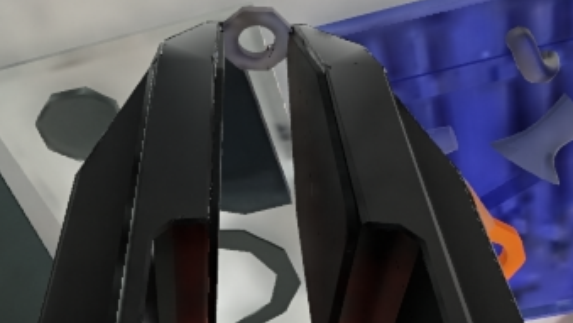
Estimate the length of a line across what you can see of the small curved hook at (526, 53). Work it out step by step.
Physical size ≈ 1.4 cm
Edges: (505, 36), (554, 76)
Size in pixels = sqrt((554 - 505)^2 + (76 - 36)^2) = 63 px
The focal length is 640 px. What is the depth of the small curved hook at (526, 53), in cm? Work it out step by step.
Distance = focal length * physical size / size in pixels = 640 * 1.4 / 63 = 14.2 cm
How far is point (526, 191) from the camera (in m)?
0.18
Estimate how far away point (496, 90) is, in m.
0.16
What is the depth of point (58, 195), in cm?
17.6
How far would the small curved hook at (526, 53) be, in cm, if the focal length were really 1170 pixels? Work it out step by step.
Distance = focal length * physical size / size in pixels = 1170 * 1.4 / 63 = 26.0 cm
